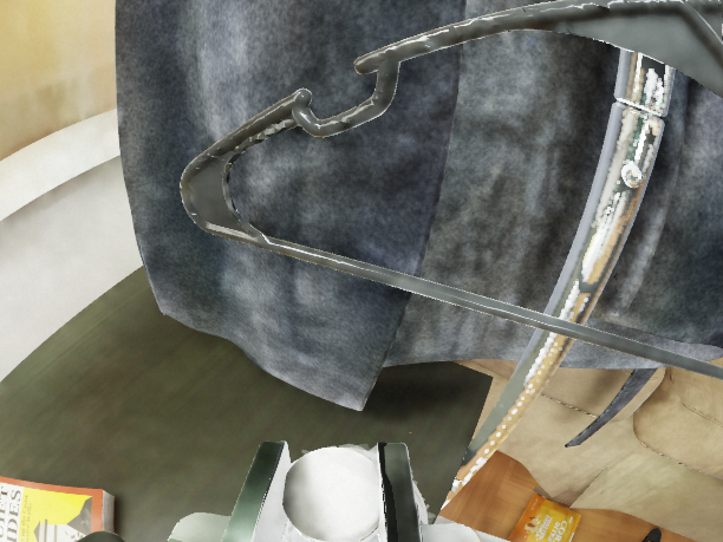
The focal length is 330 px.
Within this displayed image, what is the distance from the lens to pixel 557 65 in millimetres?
159

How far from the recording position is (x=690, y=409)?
0.252 metres

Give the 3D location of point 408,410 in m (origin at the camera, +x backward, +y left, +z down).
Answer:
(-0.296, -0.045, 0.134)

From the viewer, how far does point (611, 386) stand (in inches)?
13.45

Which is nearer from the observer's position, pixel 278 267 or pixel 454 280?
pixel 278 267

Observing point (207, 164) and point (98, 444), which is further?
point (98, 444)

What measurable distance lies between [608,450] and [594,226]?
0.544 meters

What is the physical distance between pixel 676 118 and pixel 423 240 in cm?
13.7

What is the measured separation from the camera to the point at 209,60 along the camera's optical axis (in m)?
0.149

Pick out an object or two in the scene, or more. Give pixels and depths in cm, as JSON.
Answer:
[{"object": "clothes rack", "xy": [640, 116], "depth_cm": 7.9}, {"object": "hanger", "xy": [204, 184], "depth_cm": 15.7}]

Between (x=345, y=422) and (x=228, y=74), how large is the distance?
0.289 m

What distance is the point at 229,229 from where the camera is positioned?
16.9cm

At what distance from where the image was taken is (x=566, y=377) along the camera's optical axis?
15.05 inches

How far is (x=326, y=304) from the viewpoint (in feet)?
0.649

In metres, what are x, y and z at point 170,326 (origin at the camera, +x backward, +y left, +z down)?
(-0.378, 0.250, 0.072)

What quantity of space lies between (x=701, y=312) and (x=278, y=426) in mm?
345

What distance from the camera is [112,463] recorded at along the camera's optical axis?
22.3cm

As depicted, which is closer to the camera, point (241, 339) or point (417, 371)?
point (241, 339)
